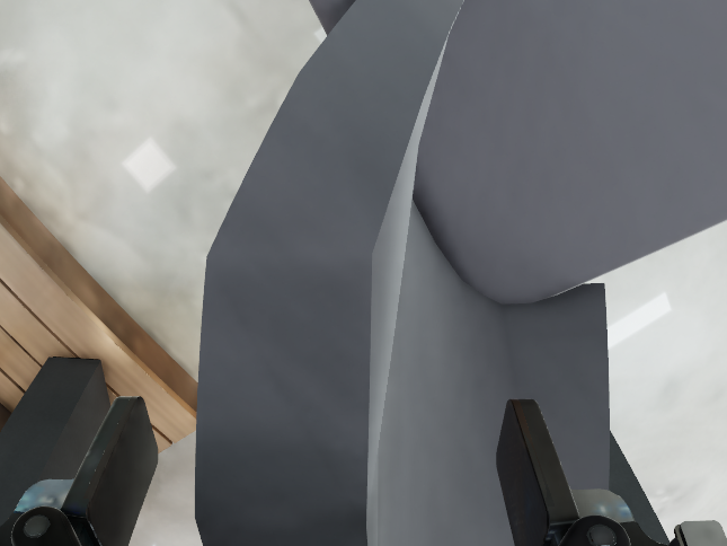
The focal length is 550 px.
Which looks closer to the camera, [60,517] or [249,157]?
[60,517]

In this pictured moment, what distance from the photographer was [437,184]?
16.83 inches

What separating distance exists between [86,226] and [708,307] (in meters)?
1.287

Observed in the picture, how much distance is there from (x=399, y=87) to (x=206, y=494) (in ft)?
0.368

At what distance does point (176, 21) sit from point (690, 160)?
741 millimetres

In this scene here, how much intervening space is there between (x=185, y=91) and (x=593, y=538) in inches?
34.97

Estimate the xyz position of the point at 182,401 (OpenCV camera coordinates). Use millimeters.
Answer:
(-345, 238, 988)

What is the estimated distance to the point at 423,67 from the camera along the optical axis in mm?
156

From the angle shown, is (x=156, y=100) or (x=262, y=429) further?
(x=156, y=100)

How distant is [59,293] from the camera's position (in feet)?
2.823

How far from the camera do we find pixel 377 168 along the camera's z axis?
0.381 ft

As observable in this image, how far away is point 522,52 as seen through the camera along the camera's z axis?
0.384 m

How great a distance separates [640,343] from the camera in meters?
1.098

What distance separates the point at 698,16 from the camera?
36.8cm

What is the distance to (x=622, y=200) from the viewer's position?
1.439 feet

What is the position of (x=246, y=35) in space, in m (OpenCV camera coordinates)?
(-0.180, -0.375, 0.802)

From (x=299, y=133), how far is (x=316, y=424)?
6.7cm

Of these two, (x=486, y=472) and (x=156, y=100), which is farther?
(x=156, y=100)

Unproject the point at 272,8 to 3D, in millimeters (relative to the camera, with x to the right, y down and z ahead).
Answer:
(-138, -413, 786)

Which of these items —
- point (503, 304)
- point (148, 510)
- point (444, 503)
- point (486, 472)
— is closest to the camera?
point (444, 503)

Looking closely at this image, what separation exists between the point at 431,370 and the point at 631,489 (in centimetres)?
63.3

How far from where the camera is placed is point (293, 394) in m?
0.103

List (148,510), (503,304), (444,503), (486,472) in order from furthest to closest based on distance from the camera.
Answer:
(148,510) > (503,304) > (486,472) > (444,503)
